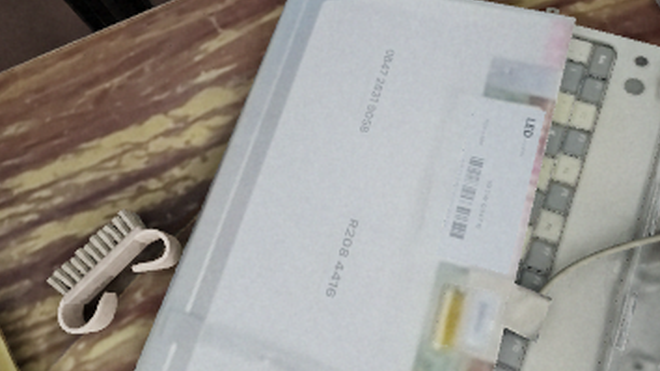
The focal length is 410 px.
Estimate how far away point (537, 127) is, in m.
0.18
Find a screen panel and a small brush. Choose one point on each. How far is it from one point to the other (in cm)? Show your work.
Screen panel: at (329, 243), depth ≈ 18.2 cm
Small brush: at (125, 232), depth ≈ 19.6 cm
Gap across the image ≈ 9.8 cm
Depth gap = 19.6 − 18.2 = 1.4 cm
Total distance = √(gap across the image² + depth gap²) = √(9.8² + 1.4²) = 9.9 cm
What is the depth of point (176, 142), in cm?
22.4
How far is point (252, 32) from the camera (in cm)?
23.7
